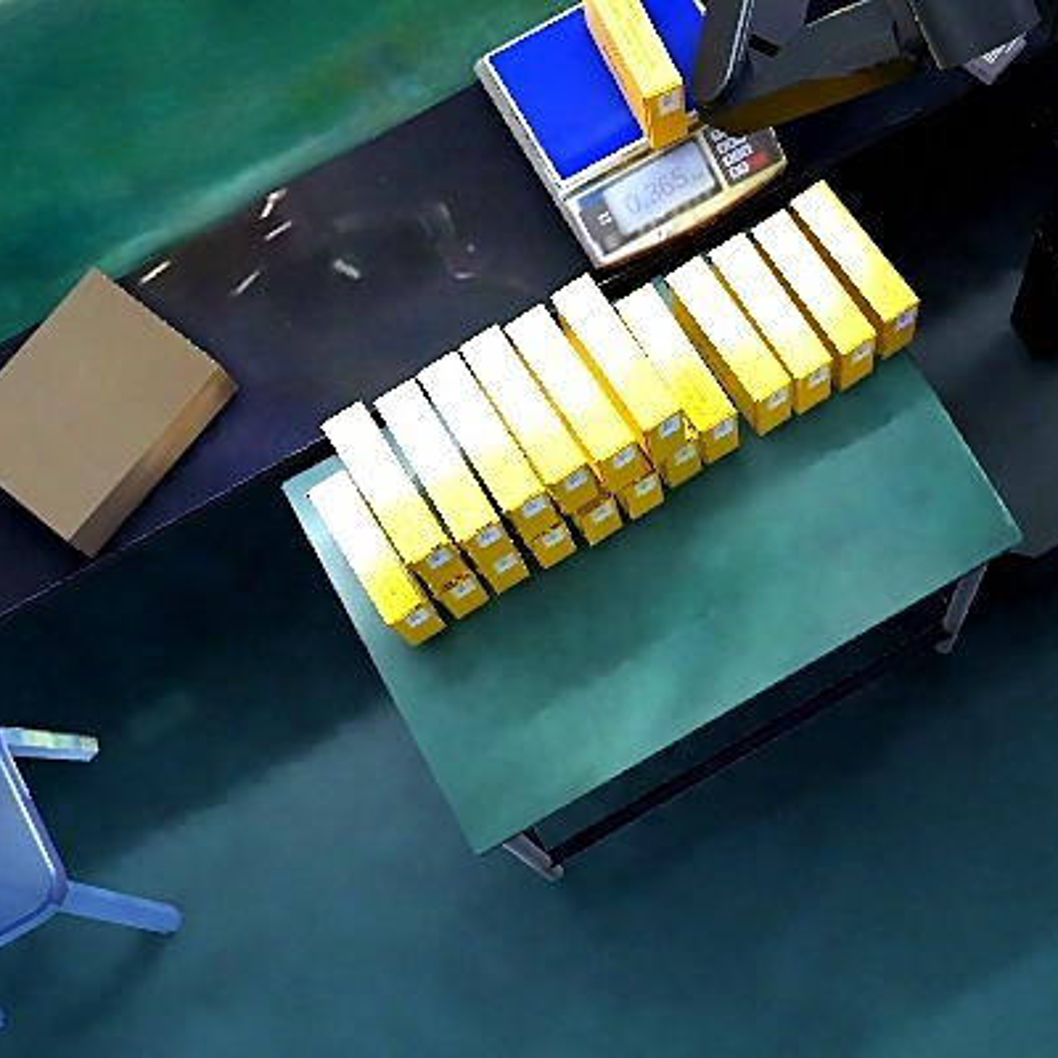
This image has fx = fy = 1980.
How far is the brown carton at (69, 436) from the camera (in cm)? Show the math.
True size ≈ 28.8 cm
Endpoints: (16, 498), (166, 324)
Apparent size = sqrt((166 - 16)^2 + (498 - 324)^2) = 230 px
Depth = focal length * true size / apparent size = 1980 * 28.8 / 230 = 247.9 cm
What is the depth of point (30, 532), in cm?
255.4
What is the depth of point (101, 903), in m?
2.900
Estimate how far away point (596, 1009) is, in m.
3.094
